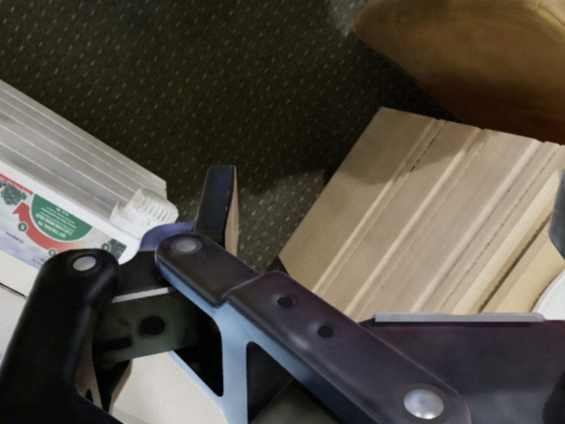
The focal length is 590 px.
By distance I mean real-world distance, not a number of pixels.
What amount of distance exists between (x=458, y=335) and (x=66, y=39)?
121.8cm

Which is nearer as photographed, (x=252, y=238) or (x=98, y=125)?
(x=98, y=125)

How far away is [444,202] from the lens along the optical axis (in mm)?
821

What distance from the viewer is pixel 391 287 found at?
817 millimetres

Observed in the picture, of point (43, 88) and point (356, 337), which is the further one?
point (43, 88)

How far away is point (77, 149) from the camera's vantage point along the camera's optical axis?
894 millimetres

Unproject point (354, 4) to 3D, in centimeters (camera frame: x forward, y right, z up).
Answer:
(126.4, 15.5, 44.5)

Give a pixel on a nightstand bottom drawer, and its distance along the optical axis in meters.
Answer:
[390,157], 1.054 meters

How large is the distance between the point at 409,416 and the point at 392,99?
4.299ft

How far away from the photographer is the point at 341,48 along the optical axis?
1.281 meters

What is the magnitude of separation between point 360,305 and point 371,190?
0.839 feet

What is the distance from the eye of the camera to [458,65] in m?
0.947

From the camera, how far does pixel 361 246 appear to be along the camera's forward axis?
960 mm

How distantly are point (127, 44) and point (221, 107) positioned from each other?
228mm

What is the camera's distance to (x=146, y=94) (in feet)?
4.008

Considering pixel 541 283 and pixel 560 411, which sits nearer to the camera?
pixel 560 411

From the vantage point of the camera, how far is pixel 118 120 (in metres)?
1.223

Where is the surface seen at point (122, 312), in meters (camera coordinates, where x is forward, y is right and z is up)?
(0.111, -0.030, -0.019)
